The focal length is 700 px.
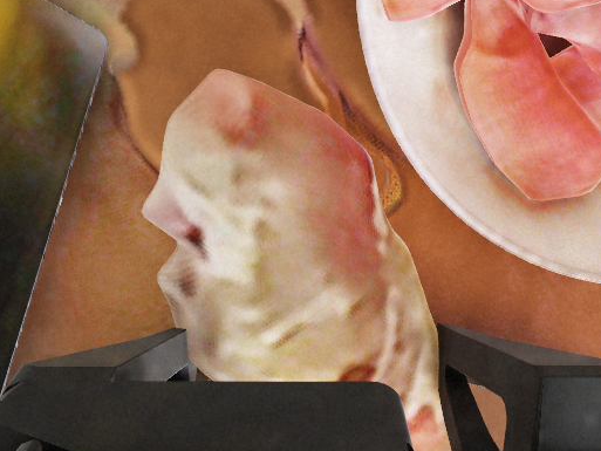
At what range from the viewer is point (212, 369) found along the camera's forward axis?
0.189 meters

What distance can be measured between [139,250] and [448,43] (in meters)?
0.136

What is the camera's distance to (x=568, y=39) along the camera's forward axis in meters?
0.227

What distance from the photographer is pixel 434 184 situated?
227 mm

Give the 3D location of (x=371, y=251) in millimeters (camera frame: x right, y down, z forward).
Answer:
(19, 7, 185)

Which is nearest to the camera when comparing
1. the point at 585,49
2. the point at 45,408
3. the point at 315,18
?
the point at 45,408

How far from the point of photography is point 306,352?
0.607 ft

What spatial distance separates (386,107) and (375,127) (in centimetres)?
3.9

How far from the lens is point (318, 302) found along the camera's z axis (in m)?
0.182

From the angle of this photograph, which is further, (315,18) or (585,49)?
(315,18)

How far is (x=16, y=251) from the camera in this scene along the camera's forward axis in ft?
0.871

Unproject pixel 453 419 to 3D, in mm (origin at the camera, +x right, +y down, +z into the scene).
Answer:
(40, 50, 182)

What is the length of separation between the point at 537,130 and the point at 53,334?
0.194 meters

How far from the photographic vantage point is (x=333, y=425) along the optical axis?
0.112m

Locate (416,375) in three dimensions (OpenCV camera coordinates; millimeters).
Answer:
(32, 42, 195)

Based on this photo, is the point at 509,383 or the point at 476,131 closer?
the point at 509,383

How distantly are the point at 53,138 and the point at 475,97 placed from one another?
0.152 meters

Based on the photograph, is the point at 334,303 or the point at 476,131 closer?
the point at 334,303

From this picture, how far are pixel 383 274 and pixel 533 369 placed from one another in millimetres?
64

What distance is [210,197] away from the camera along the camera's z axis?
177mm

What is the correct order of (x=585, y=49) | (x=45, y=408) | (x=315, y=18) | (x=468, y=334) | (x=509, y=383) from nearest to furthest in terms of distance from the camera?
1. (x=45, y=408)
2. (x=509, y=383)
3. (x=468, y=334)
4. (x=585, y=49)
5. (x=315, y=18)

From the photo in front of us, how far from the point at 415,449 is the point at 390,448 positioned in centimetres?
10.2

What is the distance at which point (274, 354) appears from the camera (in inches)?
7.28
